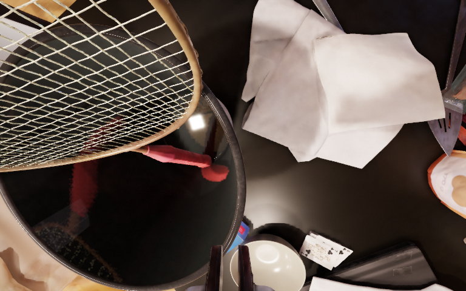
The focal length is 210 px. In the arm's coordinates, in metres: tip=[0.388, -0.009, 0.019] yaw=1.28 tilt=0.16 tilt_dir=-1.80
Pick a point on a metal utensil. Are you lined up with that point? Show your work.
Metal utensil: at (322, 5)
Going straight down, the gripper lands at: (241, 208)
Error right in the image ≈ 0.108 m
Error up in the image ≈ 0.245 m
Image right, in the arm's axes = (cos(yaw), sin(yaw)) = (cos(1.28), sin(1.28)) = (0.287, 0.958)
Image up, in the arm's axes = (-sin(yaw), cos(yaw)) = (-0.958, 0.287)
Move = error right · image right + error up · image up = 0.108 · (0.287, 0.958) + 0.245 · (-0.958, 0.287) = (-0.204, 0.174) m
Target = tip + move = (0.388, -0.009) + (-0.204, 0.174) = (0.184, 0.165) m
Distance to move = √((-0.204)² + 0.174²) = 0.268 m
Lined up (within 0.02 m)? 0.268 ≥ 0.02, so no
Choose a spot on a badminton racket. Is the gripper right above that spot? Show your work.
Badminton racket: at (175, 156)
Going straight down, the gripper lands at: (241, 208)
Error right in the image ≈ -0.119 m
Error up in the image ≈ 0.002 m
Image right, in the arm's axes = (cos(yaw), sin(yaw)) = (cos(1.28), sin(1.28)) = (0.287, 0.958)
Image up, in the arm's axes = (-sin(yaw), cos(yaw)) = (-0.958, 0.287)
Move = error right · image right + error up · image up = -0.119 · (0.287, 0.958) + 0.002 · (-0.958, 0.287) = (-0.036, -0.113) m
Target = tip + move = (0.388, -0.009) + (-0.036, -0.113) = (0.352, -0.122) m
Distance to move = √((-0.036)² + (-0.113)²) = 0.119 m
Lined up (within 0.02 m)? 0.119 ≥ 0.02, so no
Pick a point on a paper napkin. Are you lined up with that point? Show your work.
Paper napkin: at (400, 96)
Going straight down, the gripper lands at: (241, 208)
Error right in the image ≈ 0.231 m
Error up in the image ≈ 0.093 m
Image right, in the arm's axes = (cos(yaw), sin(yaw)) = (cos(1.28), sin(1.28)) = (0.287, 0.958)
Image up, in the arm's axes = (-sin(yaw), cos(yaw)) = (-0.958, 0.287)
Move = error right · image right + error up · image up = 0.231 · (0.287, 0.958) + 0.093 · (-0.958, 0.287) = (-0.023, 0.248) m
Target = tip + move = (0.388, -0.009) + (-0.023, 0.248) = (0.365, 0.239) m
Distance to move = √((-0.023)² + 0.248²) = 0.249 m
Lined up (within 0.02 m)? 0.249 ≥ 0.02, so no
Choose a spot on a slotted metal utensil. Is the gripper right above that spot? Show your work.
Slotted metal utensil: at (438, 133)
Going straight down, the gripper lands at: (241, 208)
Error right in the image ≈ 0.322 m
Error up in the image ≈ 0.030 m
Image right, in the arm's axes = (cos(yaw), sin(yaw)) = (cos(1.28), sin(1.28)) = (0.287, 0.958)
Image up, in the arm's axes = (-sin(yaw), cos(yaw)) = (-0.958, 0.287)
Move = error right · image right + error up · image up = 0.322 · (0.287, 0.958) + 0.030 · (-0.958, 0.287) = (0.064, 0.317) m
Target = tip + move = (0.388, -0.009) + (0.064, 0.317) = (0.452, 0.308) m
Distance to move = √(0.064² + 0.317²) = 0.323 m
Lined up (within 0.02 m)? 0.323 ≥ 0.02, so no
